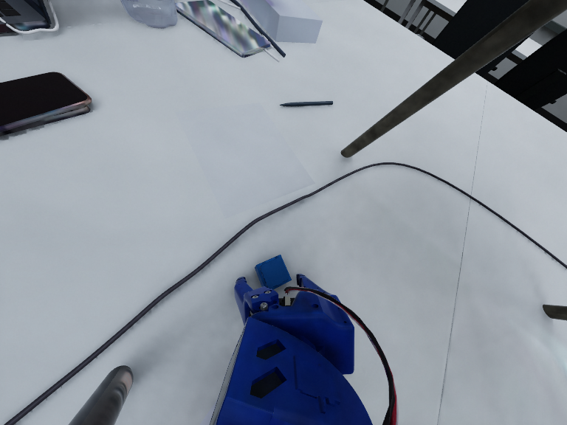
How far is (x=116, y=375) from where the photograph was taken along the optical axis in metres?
0.13

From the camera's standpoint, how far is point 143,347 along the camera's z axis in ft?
0.51

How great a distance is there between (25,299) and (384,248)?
1.335 feet

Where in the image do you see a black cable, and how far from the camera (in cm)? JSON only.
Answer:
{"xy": [97, 353], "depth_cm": 14.3}

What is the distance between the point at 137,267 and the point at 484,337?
1.535 feet

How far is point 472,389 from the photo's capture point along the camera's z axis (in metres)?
0.21

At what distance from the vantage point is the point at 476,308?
261 millimetres

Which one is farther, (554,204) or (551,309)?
(554,204)

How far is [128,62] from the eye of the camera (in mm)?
300

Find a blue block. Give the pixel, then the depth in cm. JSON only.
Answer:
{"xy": [270, 279], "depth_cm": 18.3}

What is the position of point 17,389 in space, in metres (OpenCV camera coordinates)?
(-0.204, 0.136, 0.129)

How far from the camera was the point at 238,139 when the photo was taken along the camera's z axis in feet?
0.94

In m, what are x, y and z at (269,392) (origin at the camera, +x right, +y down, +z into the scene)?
(-0.005, 0.065, 0.061)

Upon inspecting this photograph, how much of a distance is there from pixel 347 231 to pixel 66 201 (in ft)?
1.16

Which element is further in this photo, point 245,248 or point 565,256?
point 565,256

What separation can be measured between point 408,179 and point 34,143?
1.932ft

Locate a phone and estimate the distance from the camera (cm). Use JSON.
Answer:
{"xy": [48, 87], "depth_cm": 22.6}

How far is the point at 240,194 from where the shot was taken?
244mm

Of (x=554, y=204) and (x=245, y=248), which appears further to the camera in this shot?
(x=554, y=204)

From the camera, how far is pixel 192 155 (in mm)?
252
